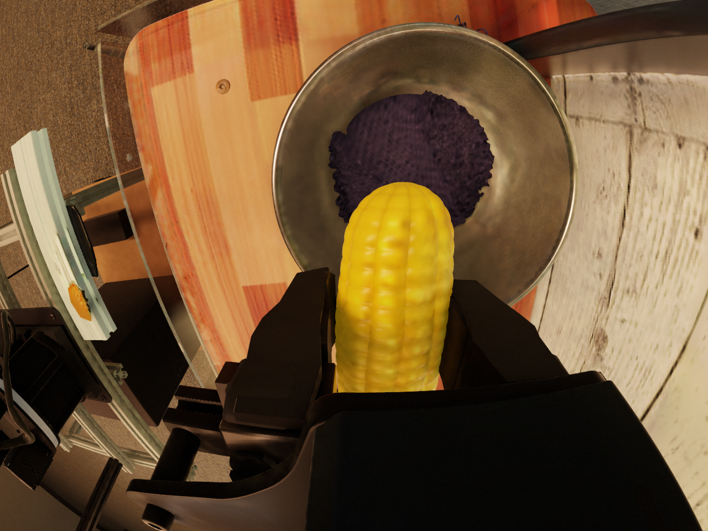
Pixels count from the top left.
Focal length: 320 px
> Is it the spot at pixel column 396, row 99 or the spot at pixel column 356, row 266 that's closer to the camera?
spot at pixel column 356, row 266
> How far off is the spot at pixel column 104, row 242 from whoever took this picture? Report lengths in millimeters. Just the number.
517
> If I drew a straight line from the spot at pixel column 379, row 161 to the silver metal container at column 548, row 186, how long would it be? Report lengths in millimeters. Just the number.
78
> Estimate depth: the silver metal container at column 548, row 186. Report lengths in millimeters. Just the number.
118
